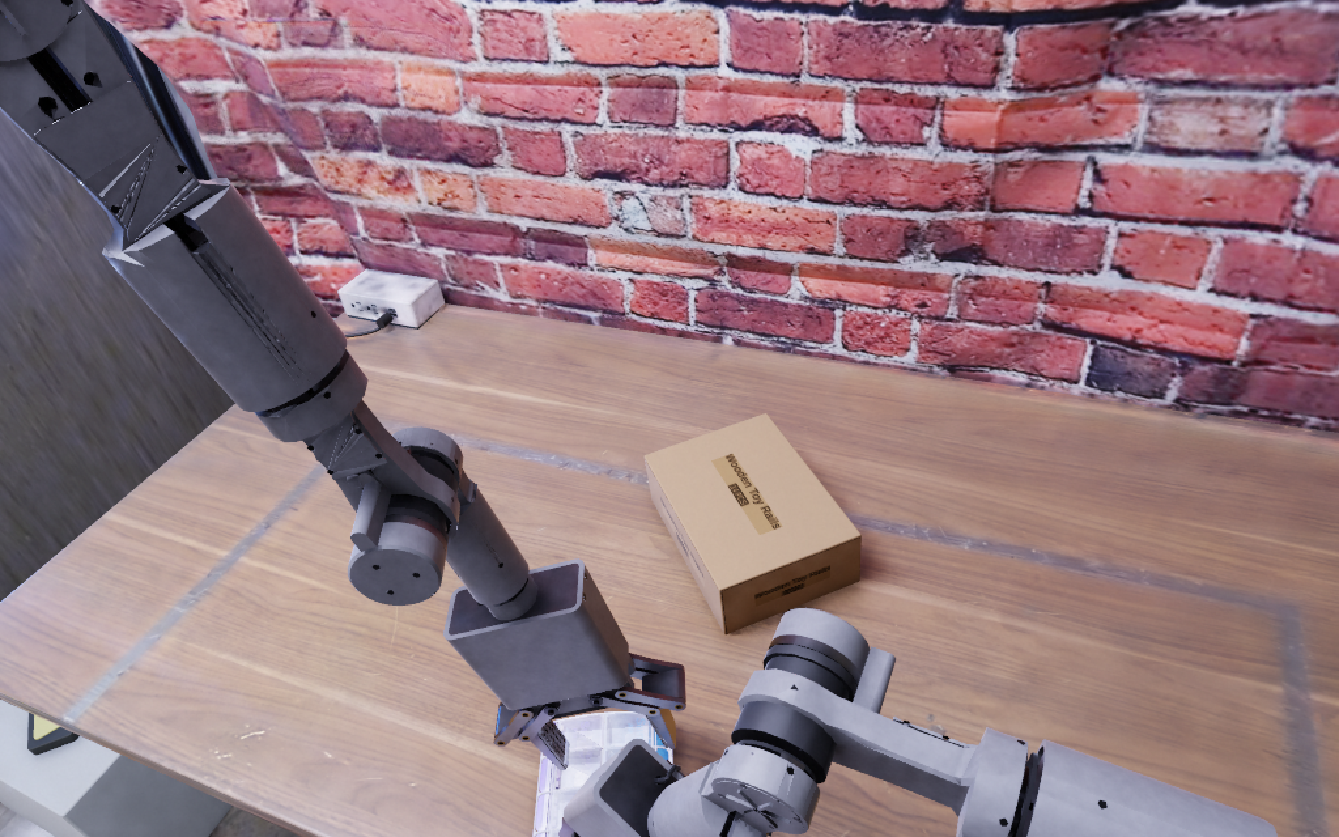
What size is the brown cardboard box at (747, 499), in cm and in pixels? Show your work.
Physical size ≈ 21.1 cm
Opposite edges: (711, 432), (803, 604)
Size in the image = √((803 − 711)² + (604 − 432)²) = 195 px
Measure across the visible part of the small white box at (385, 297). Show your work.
Physical size ≈ 15.6 cm
Opposite edges: (338, 291), (441, 306)
Size in the image = √((441 − 338)² + (306 − 291)²) = 104 px
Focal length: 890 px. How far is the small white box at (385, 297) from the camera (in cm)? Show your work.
Distance from the camera = focal length × physical size ÷ size in the image = 890 × 15.6 ÷ 104 = 133.5 cm
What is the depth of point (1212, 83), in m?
0.823
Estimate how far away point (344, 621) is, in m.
0.913
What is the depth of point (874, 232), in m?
1.021
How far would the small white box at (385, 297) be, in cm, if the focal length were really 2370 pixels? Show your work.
Distance from the camera = focal length × physical size ÷ size in the image = 2370 × 15.6 ÷ 104 = 355.5 cm
